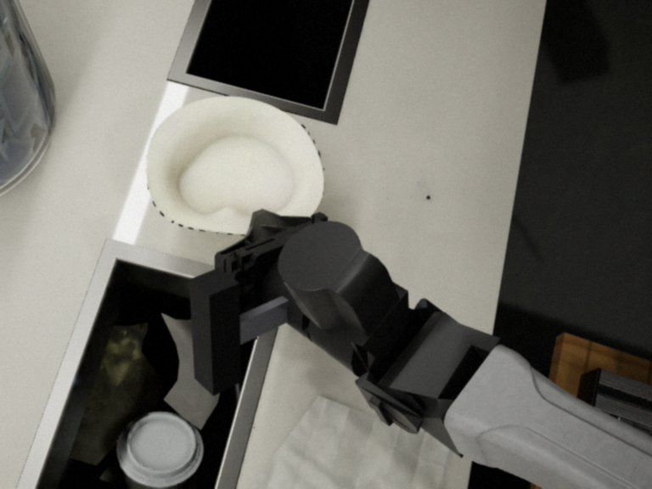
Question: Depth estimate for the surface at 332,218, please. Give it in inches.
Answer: 30.6 inches.

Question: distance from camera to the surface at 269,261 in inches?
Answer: 23.2 inches.

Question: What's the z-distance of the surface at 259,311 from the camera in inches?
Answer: 22.1 inches.

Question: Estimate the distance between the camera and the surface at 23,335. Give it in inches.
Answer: 27.8 inches.

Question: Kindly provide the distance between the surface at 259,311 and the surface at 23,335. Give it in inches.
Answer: 10.8 inches.

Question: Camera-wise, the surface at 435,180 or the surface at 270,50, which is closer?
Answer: The surface at 435,180.

